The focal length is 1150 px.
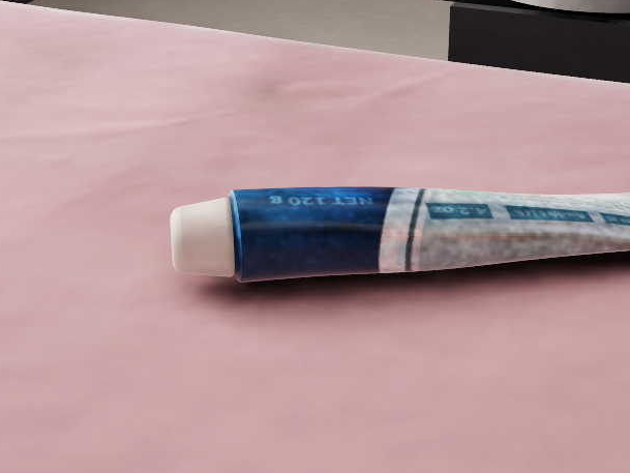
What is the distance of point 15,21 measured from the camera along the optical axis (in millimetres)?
652

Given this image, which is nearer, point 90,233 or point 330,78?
point 90,233

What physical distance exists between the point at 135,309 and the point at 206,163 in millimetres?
117

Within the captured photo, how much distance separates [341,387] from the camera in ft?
1.07

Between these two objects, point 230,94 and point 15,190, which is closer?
point 15,190

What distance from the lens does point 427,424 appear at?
312 mm

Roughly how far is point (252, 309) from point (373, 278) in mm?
44

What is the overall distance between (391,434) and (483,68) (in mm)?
304

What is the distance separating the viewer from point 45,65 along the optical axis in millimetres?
581

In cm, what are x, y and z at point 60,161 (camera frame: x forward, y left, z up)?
(47.2, 10.5, 3.1)

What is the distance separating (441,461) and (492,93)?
27.8 cm

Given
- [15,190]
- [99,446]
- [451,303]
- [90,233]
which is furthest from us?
[15,190]

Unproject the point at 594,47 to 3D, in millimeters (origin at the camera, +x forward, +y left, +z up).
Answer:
(657, -161, 109)

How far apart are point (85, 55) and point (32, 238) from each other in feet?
0.69

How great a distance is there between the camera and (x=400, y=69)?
0.57 meters

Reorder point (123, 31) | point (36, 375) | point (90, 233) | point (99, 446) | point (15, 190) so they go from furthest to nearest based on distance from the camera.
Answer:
1. point (123, 31)
2. point (15, 190)
3. point (90, 233)
4. point (36, 375)
5. point (99, 446)

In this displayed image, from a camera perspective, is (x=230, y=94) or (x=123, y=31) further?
(x=123, y=31)

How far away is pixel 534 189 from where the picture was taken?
444 millimetres

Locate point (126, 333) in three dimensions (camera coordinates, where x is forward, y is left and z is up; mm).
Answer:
(354, 58, -30)

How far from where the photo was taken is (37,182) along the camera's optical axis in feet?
1.49

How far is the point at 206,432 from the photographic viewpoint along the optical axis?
31.0 cm

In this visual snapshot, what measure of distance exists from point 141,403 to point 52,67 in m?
0.30

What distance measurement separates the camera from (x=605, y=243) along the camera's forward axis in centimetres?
38.3
